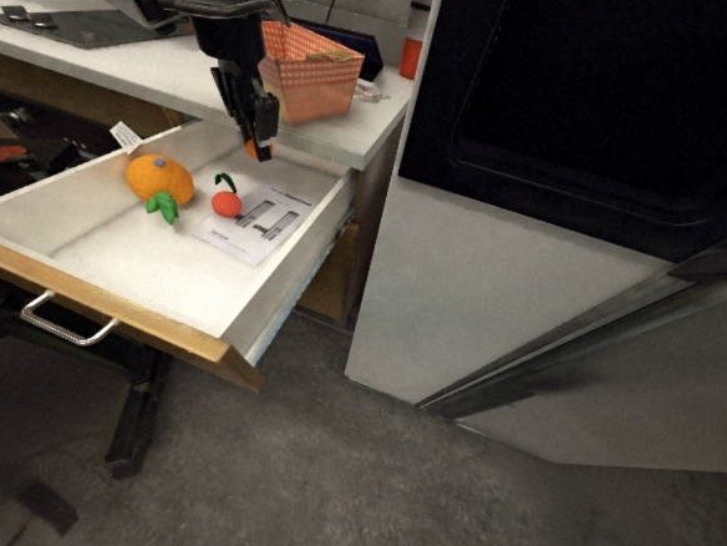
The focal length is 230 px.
**Question:** Tell me how far into the scene the orange plush pineapple at x=151, y=182 sits, measured from the camera.
[A] 0.738 meters
[B] 0.423 meters
**Answer:** B

**Question:** Tell me how far into the scene the red plush fruit at x=222, y=206 sits, measured from the camera.
[A] 2.412 meters
[B] 0.785 meters
[C] 1.376 meters
[D] 0.448 meters
**Answer:** D

**Question:** Tell me how far into the scene the spot at x=281, y=522 sits, measured from the camera.
[A] 0.345 meters
[B] 0.751 meters
[C] 1.637 meters
**Answer:** B

**Question:** Tell me how far into the scene the spot at x=191, y=217 sits, measured from the camera.
[A] 1.712 meters
[B] 0.902 meters
[C] 0.475 meters
**Answer:** C

**Question:** Tell me how far into the scene the instruction booklet at x=243, y=233 sits, measured from the camera.
[A] 0.462 meters
[B] 0.326 meters
**Answer:** A

**Question:** Tell me how far into the scene the plastic bag at x=371, y=94 sits, measured from the camera.
[A] 0.921 meters
[B] 1.682 meters
[C] 0.504 meters
[D] 0.276 meters
**Answer:** C

**Question:** what depth is the spot at x=117, y=505 at
[A] 0.739 meters
[B] 0.253 meters
[C] 0.433 meters
**Answer:** A

